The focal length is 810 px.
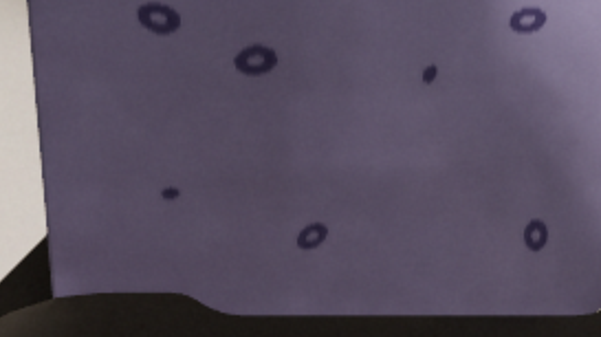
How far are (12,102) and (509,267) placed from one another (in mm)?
209

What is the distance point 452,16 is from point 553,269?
4.0cm

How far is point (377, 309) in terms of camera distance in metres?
0.120

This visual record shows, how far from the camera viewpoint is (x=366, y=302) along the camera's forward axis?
4.70 inches

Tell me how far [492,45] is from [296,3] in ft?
0.087

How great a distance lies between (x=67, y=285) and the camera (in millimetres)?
119

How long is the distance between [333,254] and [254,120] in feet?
0.075

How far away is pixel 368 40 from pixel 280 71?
1.2cm

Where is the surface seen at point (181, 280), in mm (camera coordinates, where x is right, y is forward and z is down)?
(-17, 118, 16)

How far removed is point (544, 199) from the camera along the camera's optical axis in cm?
11.3

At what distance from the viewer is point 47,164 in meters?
0.112

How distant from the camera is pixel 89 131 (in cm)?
11.1

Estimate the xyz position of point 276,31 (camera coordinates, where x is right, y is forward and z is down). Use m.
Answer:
(-0.003, 0.105, -0.018)

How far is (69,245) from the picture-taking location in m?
0.117

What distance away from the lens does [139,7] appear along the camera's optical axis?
0.104 m

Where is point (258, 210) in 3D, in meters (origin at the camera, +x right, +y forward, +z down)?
(-0.006, 0.114, 0.006)

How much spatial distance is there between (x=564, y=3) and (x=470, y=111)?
0.061 feet

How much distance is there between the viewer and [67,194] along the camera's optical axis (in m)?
0.114
